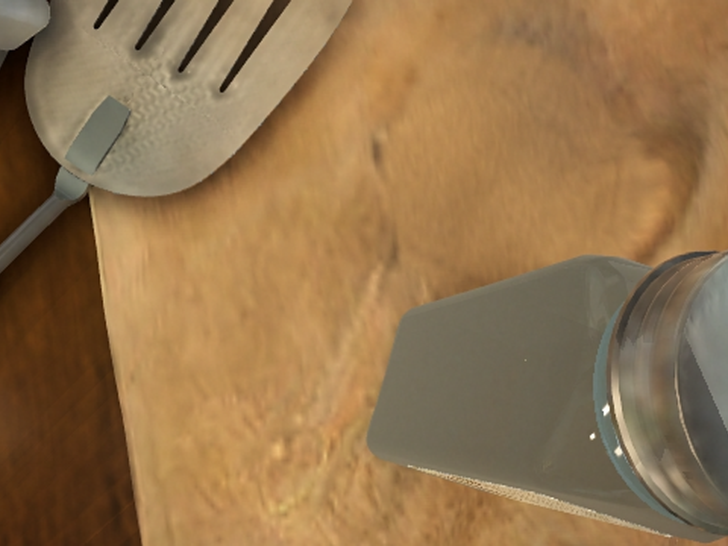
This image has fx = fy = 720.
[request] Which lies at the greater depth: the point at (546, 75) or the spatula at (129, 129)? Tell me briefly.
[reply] The point at (546, 75).
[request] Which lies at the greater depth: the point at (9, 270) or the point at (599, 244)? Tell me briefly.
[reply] The point at (599, 244).
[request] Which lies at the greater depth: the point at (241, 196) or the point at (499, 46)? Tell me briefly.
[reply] The point at (499, 46).
